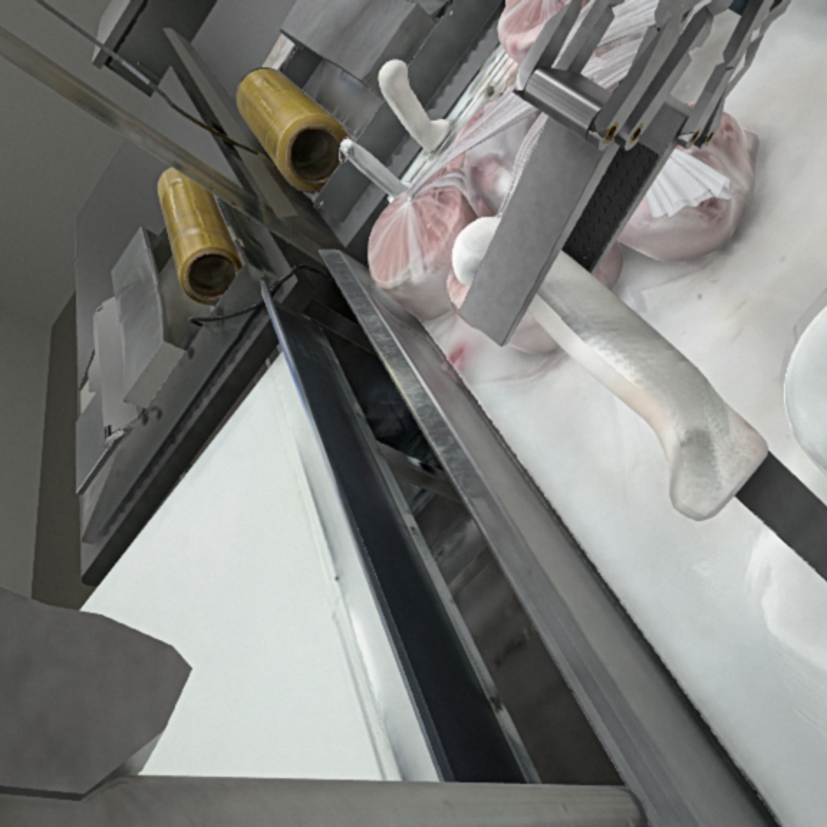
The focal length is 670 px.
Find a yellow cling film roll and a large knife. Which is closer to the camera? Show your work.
Yellow cling film roll: pixel (262, 94), depth ≈ 102.3 cm
Large knife: pixel (672, 389), depth ≈ 23.6 cm
Depths: 23.6 < 102.3
Closer: large knife
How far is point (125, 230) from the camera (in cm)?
183.9
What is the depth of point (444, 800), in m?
0.239
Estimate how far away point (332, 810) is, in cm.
20.2
